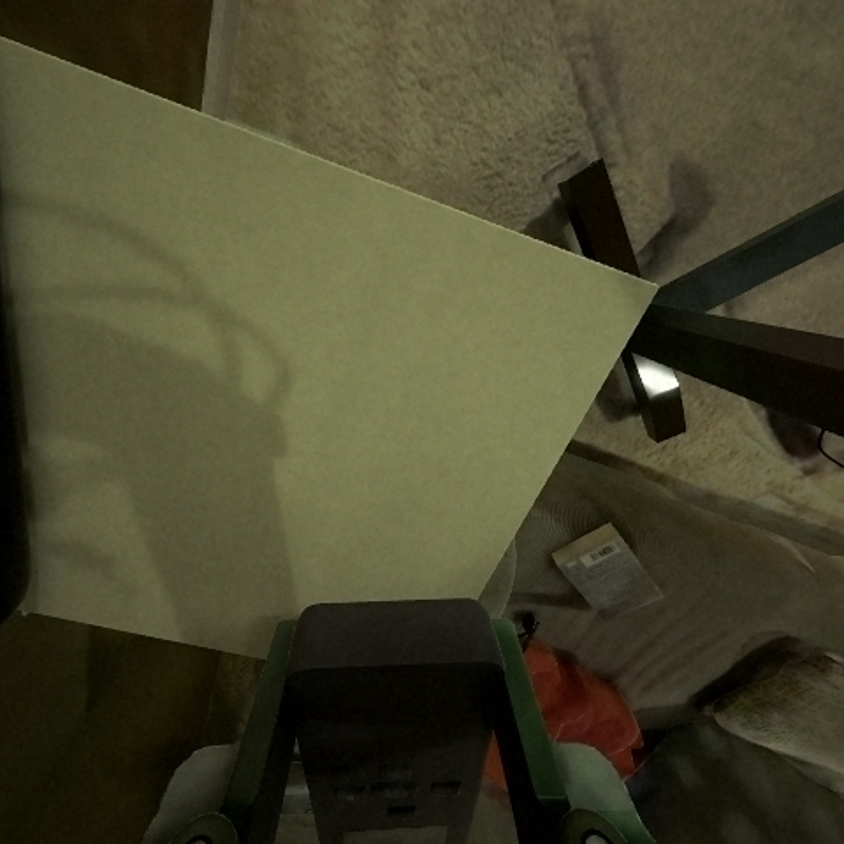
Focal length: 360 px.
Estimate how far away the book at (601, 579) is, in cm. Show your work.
Physical span ≈ 10.7 cm
Edges: (582, 594), (634, 556)
Span in pixels = √((634 − 582)² + (594 − 556)²) = 64 px
Depth = focal length × physical span / span in pixels = 360 × 10.7 / 64 = 60.2 cm
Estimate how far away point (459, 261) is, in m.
0.131
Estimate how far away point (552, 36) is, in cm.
65.4
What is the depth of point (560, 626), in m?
0.690
